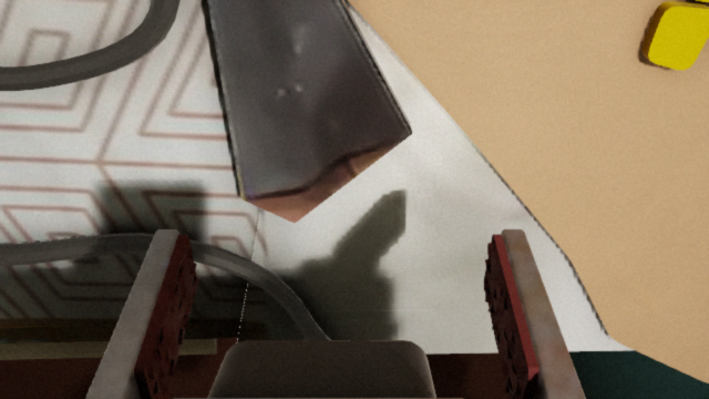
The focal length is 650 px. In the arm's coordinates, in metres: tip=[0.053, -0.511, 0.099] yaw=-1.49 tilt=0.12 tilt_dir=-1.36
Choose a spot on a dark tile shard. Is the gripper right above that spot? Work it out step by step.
Dark tile shard: pixel (281, 59)
Spot straight below the gripper: (325, 156)
Offset right in the picture ≈ -0.010 m
Offset up in the picture ≈ 0.032 m
Picture right, in the arm's axes = (cos(yaw), sin(yaw)) = (cos(-1.49), sin(-1.49)) = (0.081, -0.997)
Picture up, in the arm's axes = (-sin(yaw), cos(yaw)) = (0.997, 0.081)
Move = offset right · picture right + offset up · picture up = -0.010 · (0.081, -0.997) + 0.032 · (0.997, 0.081) = (0.031, 0.013) m
Goal = tip + move = (0.053, -0.511) + (0.031, 0.013) = (0.084, -0.498) m
Length of the move = √(0.031² + 0.013²) = 0.034 m
Lined up (within 0.02 m)? 0.034 ≥ 0.02, so no
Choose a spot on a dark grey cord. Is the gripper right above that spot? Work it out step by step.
Dark grey cord: pixel (154, 32)
Spot straight below the gripper: (325, 156)
Offset right in the picture ≈ -0.043 m
Offset up in the picture ≈ 0.041 m
Picture right, in the arm's axes = (cos(yaw), sin(yaw)) = (cos(-1.49), sin(-1.49)) = (0.081, -0.997)
Picture up, in the arm's axes = (-sin(yaw), cos(yaw)) = (0.997, 0.081)
Move = offset right · picture right + offset up · picture up = -0.043 · (0.081, -0.997) + 0.041 · (0.997, 0.081) = (0.037, 0.046) m
Goal = tip + move = (0.053, -0.511) + (0.037, 0.046) = (0.090, -0.465) m
Length of the move = √(0.037² + 0.046²) = 0.059 m
Lined up (within 0.02 m)? 0.059 ≥ 0.02, so no
